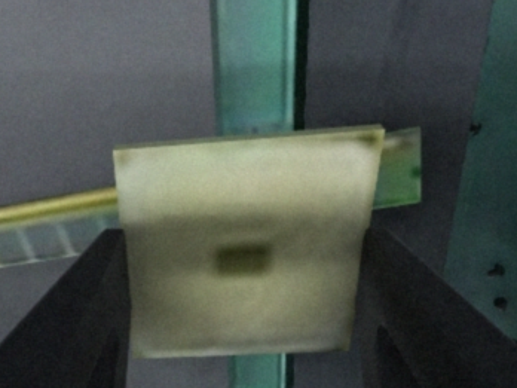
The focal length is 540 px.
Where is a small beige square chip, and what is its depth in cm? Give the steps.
Position in the image: (257, 241)
Edge pixels: (127, 255), (363, 237)
Size in the image = sqrt((363 - 127)**2 + (255 - 237)**2) = 237 px
Physical size ~ 3.8 cm
Depth = focal length * physical size / size in the image = 540 * 3.8 / 237 = 8.7 cm
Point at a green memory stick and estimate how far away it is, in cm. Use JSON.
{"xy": [61, 225], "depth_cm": 14.5}
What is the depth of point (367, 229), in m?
0.084
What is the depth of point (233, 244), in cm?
8.7
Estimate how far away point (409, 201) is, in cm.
12.5
